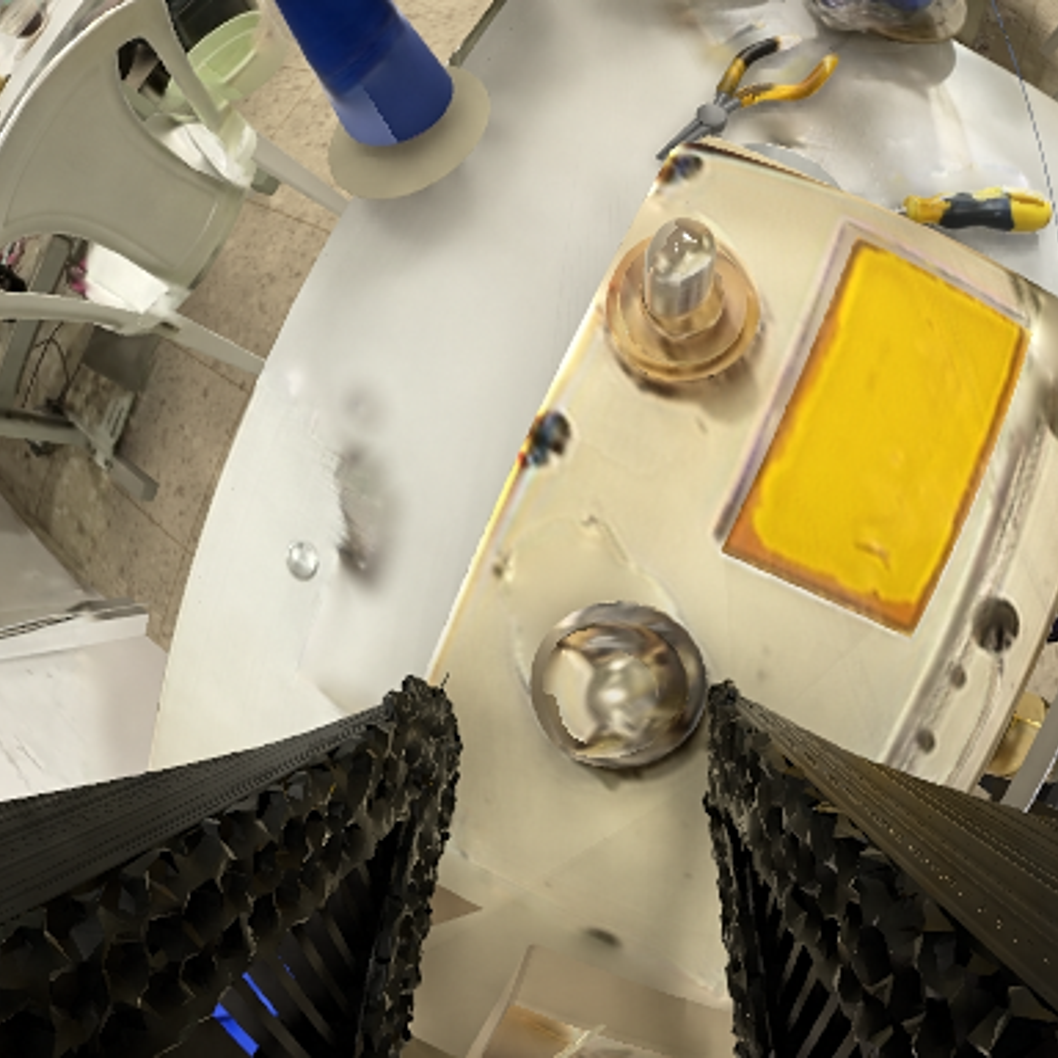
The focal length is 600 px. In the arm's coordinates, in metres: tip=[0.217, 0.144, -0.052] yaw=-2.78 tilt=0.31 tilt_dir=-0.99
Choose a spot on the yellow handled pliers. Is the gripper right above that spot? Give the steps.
Yellow handled pliers: pixel (714, 117)
Spot straight below the gripper: (583, 718)
Gap right in the picture ≈ 0.048 m
Gap up in the picture ≈ 0.277 m
Picture right, in the arm's axes = (cos(yaw), sin(yaw)) = (cos(-2.78), sin(-2.78)) = (-0.935, -0.354)
Picture up, in the arm's axes = (-sin(yaw), cos(yaw)) = (0.354, -0.935)
Move = gap right · picture right + gap up · picture up = 0.048 · (-0.935, -0.354) + 0.277 · (0.354, -0.935) = (0.053, -0.276) m
Goal = tip + move = (0.217, 0.144) + (0.053, -0.276) = (0.270, -0.132) m
Length of the move = √(0.053² + (-0.276)²) = 0.281 m
Lined up (within 0.02 m)? 0.281 ≥ 0.02, so no
